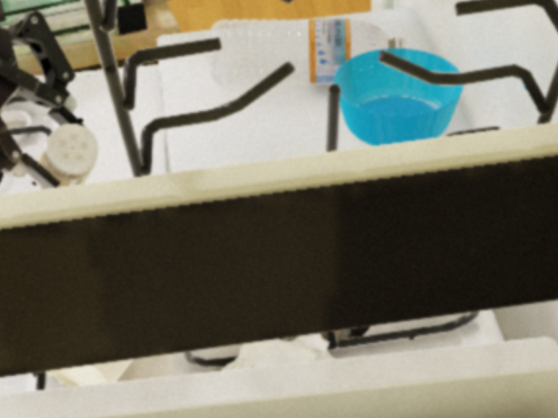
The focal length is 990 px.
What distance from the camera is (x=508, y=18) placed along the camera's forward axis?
822mm

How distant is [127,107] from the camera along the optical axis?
0.476 m

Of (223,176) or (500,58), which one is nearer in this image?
(223,176)

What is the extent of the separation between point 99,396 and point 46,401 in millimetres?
33

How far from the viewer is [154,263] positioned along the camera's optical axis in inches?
18.81

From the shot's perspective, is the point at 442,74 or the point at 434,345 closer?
the point at 442,74

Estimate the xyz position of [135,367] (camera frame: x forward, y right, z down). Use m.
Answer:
(0.754, -0.110, 0.122)

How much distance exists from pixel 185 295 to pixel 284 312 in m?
0.054

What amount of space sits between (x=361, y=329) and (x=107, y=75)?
0.484 meters

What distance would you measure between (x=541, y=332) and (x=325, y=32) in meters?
0.362

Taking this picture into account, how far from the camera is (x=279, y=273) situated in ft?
1.620

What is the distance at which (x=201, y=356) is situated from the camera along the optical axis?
31.10 inches

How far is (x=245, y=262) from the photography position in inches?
19.13

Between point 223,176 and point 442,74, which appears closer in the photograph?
point 223,176

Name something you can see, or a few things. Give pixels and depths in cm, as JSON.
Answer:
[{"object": "black stove grate", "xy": [123, 108], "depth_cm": 47.7}]

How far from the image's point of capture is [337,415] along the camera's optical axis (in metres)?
0.609

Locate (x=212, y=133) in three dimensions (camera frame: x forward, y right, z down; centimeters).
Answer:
(96.5, -6.5, -7.3)

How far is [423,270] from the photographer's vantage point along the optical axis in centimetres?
50.7
